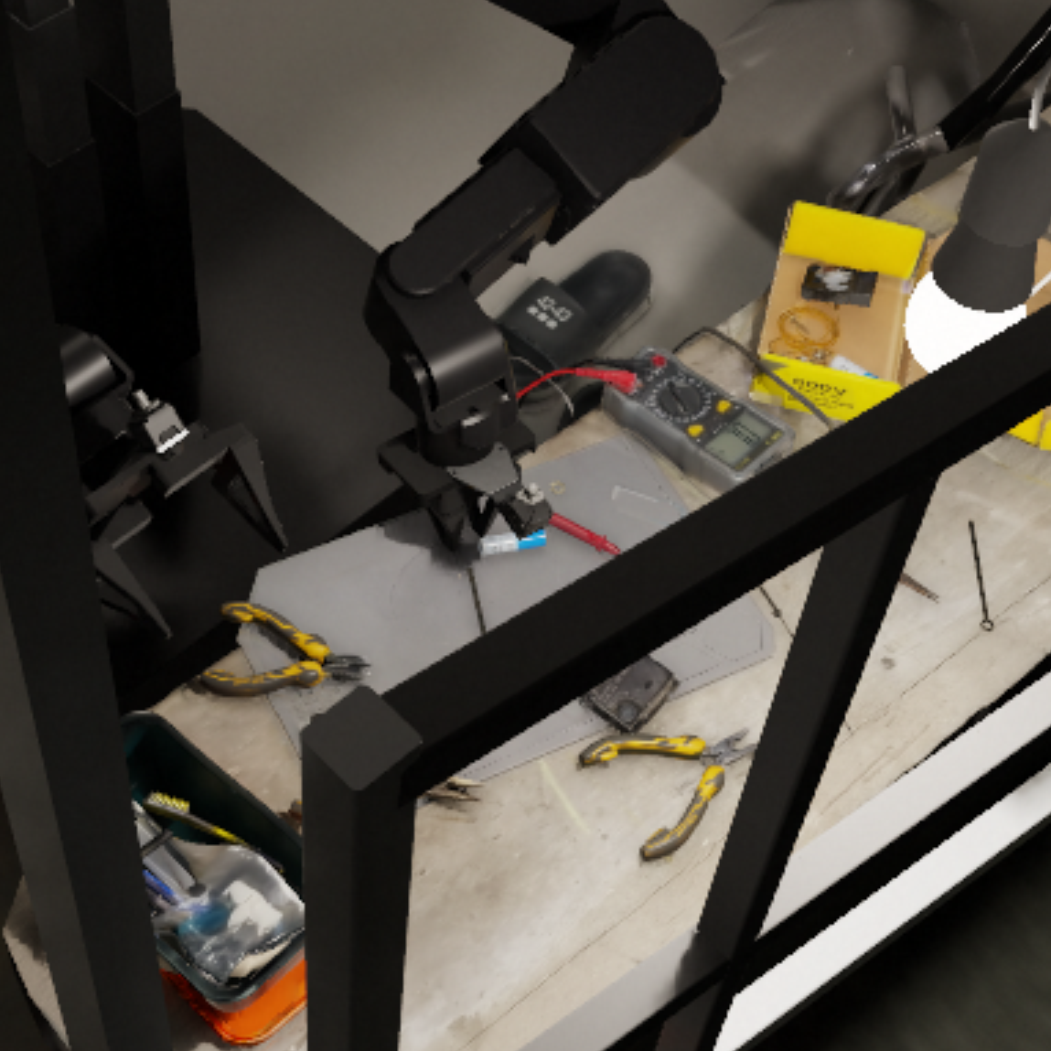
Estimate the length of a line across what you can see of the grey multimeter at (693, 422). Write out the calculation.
Real span: about 7.0 cm
Endpoints: (666, 457), (721, 389)
Apparent span = sqrt((721 - 666)^2 + (457 - 389)^2) = 87 px
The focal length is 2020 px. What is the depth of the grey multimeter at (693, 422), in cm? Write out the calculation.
Distance = focal length * real span / apparent span = 2020 * 7.0 / 87 = 162.5 cm
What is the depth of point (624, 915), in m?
1.362
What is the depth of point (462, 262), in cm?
140.5
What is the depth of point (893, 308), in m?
1.710
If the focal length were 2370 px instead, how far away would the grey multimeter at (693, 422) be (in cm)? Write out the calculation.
Distance = focal length * real span / apparent span = 2370 * 7.0 / 87 = 190.7 cm
